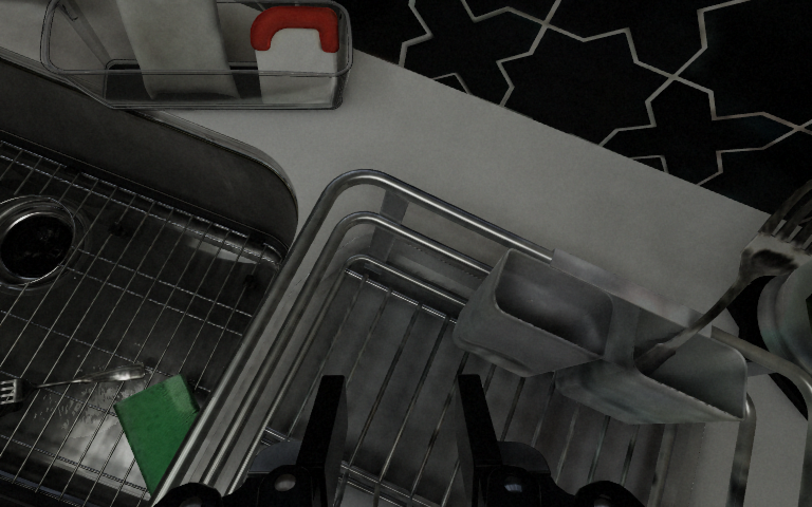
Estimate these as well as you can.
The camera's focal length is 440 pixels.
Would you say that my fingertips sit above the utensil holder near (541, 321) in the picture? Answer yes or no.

No.

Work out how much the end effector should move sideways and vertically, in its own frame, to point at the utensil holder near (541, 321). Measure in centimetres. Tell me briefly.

It's 9.6 cm right and 5.5 cm down.

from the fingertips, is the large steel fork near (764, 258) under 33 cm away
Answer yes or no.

yes

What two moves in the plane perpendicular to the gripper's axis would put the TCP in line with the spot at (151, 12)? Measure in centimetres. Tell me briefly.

It's 19.1 cm left and 15.1 cm up.

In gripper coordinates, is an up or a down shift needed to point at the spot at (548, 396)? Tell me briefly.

The gripper should go down.

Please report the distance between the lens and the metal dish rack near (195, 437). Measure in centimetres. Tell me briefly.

Close to 20.4 cm.

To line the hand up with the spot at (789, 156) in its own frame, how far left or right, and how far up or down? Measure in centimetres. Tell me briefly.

Move the gripper 32.5 cm right and 4.3 cm up.

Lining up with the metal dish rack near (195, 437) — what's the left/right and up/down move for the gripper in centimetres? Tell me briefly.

Jog 9.7 cm left and 5.7 cm down.

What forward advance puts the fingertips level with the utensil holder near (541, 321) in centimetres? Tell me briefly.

Still 14.7 cm.

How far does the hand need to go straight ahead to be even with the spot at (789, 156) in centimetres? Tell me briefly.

Approximately 25.4 cm.

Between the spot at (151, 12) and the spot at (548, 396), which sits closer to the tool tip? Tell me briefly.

The spot at (548, 396) is nearest.

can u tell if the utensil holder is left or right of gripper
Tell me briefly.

right

